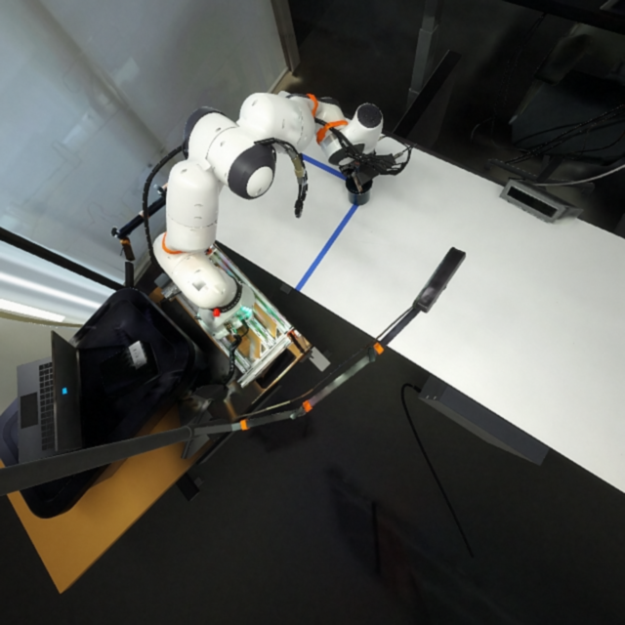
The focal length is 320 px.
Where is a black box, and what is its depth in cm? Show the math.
Position in the image: (126, 363)
Opposite edges: (119, 351), (139, 387)
Size in pixels = √((139 - 119)² + (387 - 351)²) = 41 px
Actual size ≈ 12.4 cm
Depth = focal length · actual size / size in pixels = 320 · 12.4 / 41 = 96.8 cm
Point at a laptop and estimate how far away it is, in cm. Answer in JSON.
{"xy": [47, 415], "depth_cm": 99.7}
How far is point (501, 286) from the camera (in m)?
1.161
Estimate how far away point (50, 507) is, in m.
0.921
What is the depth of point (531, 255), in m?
1.170
